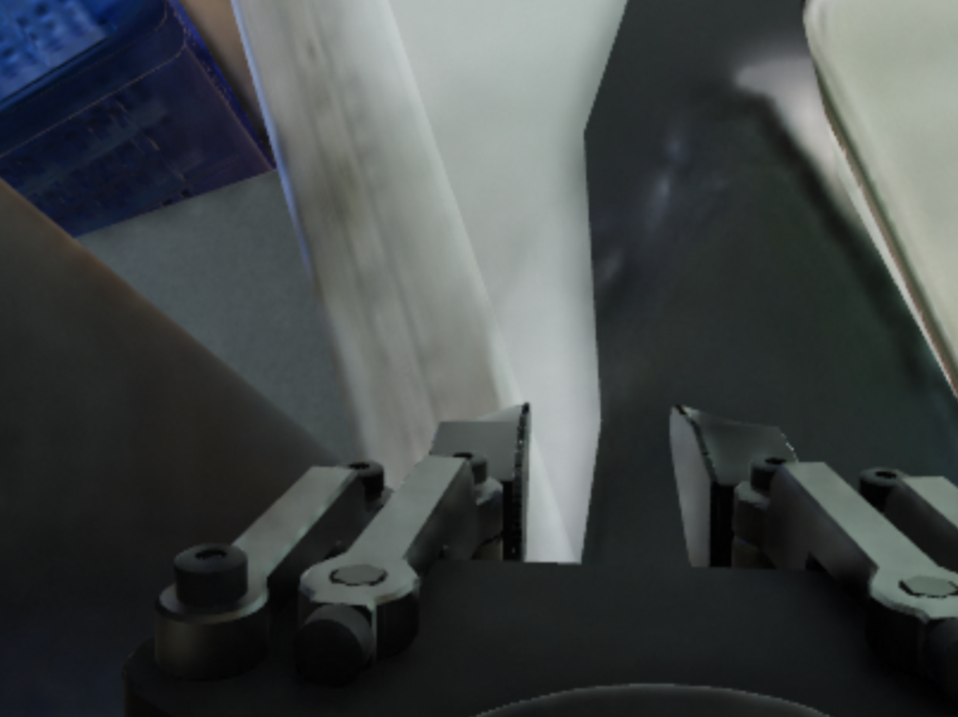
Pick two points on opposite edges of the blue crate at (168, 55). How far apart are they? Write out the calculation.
True size ≈ 16.3 cm
Edge pixels: (48, 204), (216, 66)
Apparent size = √((216 - 48)² + (204 - 66)²) = 217 px
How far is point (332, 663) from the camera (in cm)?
11.4
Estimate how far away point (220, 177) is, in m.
1.056
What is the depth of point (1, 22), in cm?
80.5
